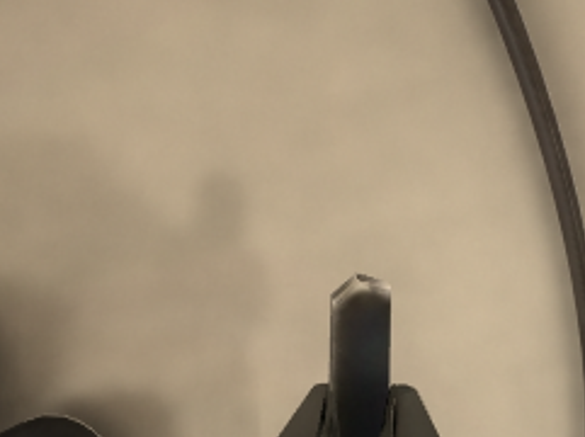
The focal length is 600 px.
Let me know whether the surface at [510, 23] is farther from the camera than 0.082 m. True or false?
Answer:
True.
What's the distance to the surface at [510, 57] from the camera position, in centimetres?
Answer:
About 13.0 cm.
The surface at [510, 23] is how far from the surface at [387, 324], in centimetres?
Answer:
About 7.7 cm.
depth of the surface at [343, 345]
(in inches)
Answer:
About 3.6 in.
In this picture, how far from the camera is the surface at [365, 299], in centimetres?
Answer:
About 9.0 cm.
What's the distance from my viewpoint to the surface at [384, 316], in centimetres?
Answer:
About 9.0 cm.
